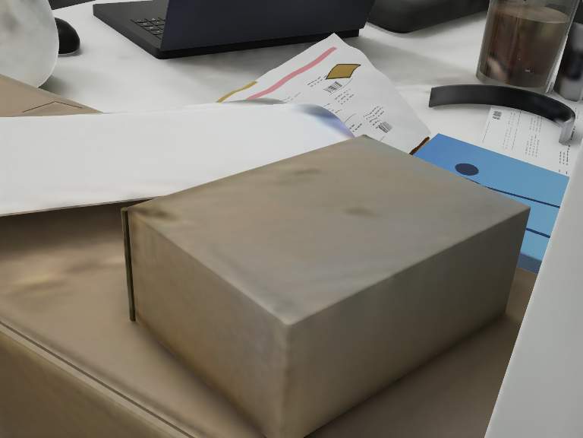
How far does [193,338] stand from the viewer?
24.7cm

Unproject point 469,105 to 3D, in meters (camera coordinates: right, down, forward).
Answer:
(0.195, -0.124, 0.760)

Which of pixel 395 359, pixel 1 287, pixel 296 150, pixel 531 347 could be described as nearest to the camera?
pixel 531 347

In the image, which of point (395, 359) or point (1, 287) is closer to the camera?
point (395, 359)

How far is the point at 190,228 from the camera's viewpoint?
244 mm

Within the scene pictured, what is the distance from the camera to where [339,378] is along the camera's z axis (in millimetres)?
233

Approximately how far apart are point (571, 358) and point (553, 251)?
23mm

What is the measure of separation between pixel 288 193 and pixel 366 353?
0.071 meters

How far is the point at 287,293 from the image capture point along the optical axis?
0.216 meters

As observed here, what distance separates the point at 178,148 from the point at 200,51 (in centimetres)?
48.1

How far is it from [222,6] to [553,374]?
714mm

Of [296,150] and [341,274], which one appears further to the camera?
[296,150]

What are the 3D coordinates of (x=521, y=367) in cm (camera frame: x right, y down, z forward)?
(4.7, 3.0, 14.1)

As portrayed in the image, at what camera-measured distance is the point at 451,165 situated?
1.657 feet

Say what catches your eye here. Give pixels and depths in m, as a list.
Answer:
- black band [448, 93]: 0.744 m
- small brown cardboard box [304, 341]: 0.211 m

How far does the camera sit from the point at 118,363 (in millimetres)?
257

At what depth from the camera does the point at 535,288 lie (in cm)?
13.3

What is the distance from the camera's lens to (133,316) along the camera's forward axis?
0.906 ft
